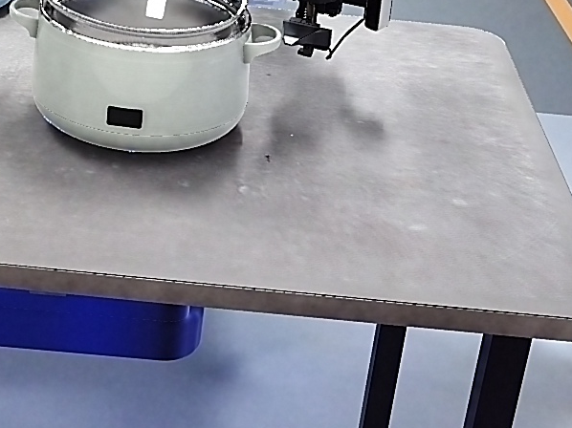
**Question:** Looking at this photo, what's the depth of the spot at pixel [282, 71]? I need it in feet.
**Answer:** about 5.8 ft

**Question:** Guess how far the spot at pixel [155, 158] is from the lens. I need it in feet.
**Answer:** about 4.9 ft

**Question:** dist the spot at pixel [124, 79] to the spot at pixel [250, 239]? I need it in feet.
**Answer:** about 0.7 ft

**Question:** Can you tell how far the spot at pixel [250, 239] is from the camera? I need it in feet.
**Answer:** about 4.5 ft

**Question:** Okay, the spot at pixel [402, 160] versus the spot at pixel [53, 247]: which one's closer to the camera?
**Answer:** the spot at pixel [53, 247]

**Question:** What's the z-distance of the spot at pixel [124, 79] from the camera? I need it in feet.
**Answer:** about 4.7 ft

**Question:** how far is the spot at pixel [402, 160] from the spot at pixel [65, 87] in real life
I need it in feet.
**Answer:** about 1.3 ft

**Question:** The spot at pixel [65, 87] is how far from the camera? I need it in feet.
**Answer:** about 4.8 ft

